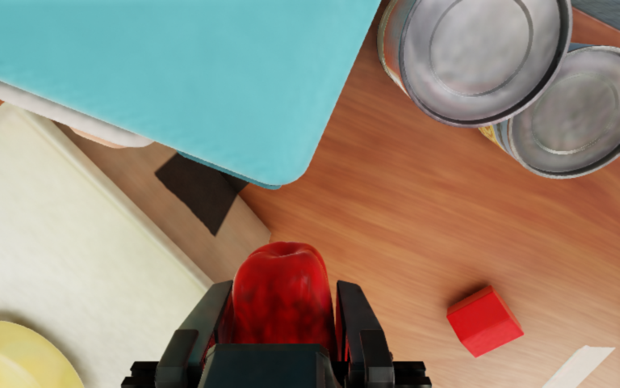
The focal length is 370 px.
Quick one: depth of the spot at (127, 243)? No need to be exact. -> 17 centimetres
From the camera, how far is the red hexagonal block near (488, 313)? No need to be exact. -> 27 centimetres
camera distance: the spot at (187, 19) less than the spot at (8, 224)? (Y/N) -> Y
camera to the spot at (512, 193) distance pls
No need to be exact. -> 26 centimetres
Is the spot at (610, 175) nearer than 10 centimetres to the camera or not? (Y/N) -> N
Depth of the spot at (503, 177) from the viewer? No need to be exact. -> 26 centimetres
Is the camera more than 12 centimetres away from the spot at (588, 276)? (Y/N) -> Y
